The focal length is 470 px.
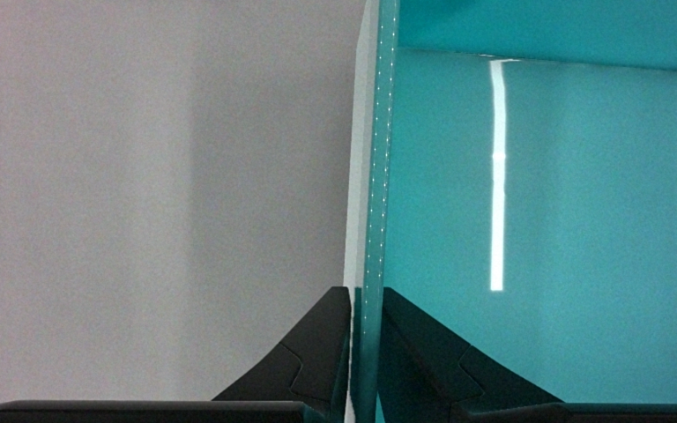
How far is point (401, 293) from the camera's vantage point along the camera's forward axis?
0.182 metres

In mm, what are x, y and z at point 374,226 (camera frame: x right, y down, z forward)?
(7, 3, 86)

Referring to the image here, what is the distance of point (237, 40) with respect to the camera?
20.1 cm

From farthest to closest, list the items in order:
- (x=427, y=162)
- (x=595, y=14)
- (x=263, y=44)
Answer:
(x=263, y=44) → (x=427, y=162) → (x=595, y=14)

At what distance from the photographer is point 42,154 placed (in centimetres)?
19.5

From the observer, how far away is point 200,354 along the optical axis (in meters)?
0.206

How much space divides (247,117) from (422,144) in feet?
0.253

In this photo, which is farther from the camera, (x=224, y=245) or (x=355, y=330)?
(x=224, y=245)

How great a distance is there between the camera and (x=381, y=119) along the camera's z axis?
85 millimetres

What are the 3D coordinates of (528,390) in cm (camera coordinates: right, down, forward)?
(2.5, 2.4, 6.3)

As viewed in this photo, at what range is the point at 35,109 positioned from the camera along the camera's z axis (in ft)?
0.635

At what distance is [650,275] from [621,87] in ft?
0.252

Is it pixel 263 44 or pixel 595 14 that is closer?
pixel 595 14

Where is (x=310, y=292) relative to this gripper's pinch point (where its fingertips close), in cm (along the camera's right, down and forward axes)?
(-1.7, 1.3, 9.8)

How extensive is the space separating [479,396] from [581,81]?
0.164 metres

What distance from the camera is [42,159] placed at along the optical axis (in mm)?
195

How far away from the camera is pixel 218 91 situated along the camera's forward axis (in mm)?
201

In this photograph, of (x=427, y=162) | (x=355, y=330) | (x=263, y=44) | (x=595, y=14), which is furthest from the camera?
(x=263, y=44)

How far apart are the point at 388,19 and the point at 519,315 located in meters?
0.142

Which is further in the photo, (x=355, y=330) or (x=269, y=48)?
(x=269, y=48)

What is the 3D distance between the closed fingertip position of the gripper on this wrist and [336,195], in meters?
0.102

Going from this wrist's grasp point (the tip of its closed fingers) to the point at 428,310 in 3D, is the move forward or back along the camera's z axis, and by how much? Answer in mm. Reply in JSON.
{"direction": "forward", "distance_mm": 71}

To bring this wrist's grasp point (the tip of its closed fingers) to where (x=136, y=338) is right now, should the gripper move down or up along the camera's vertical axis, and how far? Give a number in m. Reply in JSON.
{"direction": "down", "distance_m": 0.032}

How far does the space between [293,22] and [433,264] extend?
0.119 metres

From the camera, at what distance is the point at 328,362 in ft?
0.227

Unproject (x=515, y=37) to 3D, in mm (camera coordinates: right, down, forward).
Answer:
(62, -61, 165)

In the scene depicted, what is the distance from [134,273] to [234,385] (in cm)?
15.7
